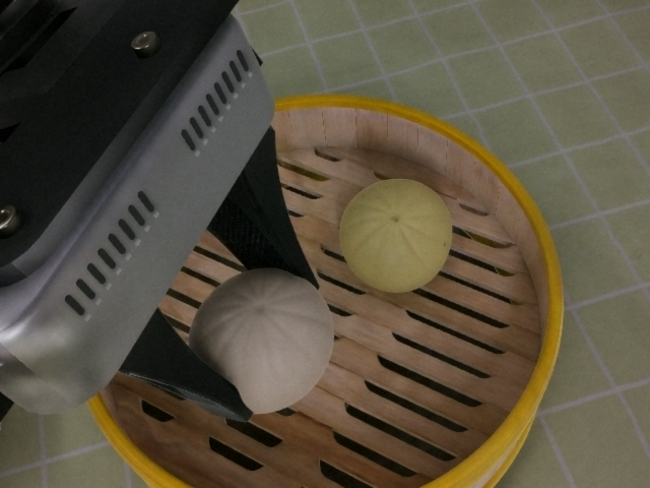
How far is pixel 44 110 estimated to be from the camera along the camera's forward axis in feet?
0.467

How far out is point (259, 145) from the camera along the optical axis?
23.5cm

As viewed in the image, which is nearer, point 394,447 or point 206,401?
point 206,401

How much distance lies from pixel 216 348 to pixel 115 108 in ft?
0.409

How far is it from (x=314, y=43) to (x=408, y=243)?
0.217 meters

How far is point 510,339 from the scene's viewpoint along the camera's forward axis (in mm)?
344

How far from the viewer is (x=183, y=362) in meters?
0.224

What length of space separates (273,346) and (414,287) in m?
0.124

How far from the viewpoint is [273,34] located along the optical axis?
1.674ft

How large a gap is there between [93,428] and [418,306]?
6.76 inches

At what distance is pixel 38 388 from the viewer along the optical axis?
12.5cm

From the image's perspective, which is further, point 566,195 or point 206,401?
point 566,195

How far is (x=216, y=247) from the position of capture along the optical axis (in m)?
0.386

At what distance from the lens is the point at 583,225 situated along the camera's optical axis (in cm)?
40.5

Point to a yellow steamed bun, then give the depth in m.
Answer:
(377, 222), 0.340 m

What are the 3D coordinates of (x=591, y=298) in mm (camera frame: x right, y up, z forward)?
(138, -28, 381)

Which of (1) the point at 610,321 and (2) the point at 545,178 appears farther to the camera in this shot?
(2) the point at 545,178

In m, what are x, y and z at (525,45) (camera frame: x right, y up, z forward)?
(0.131, 0.130, 0.482)
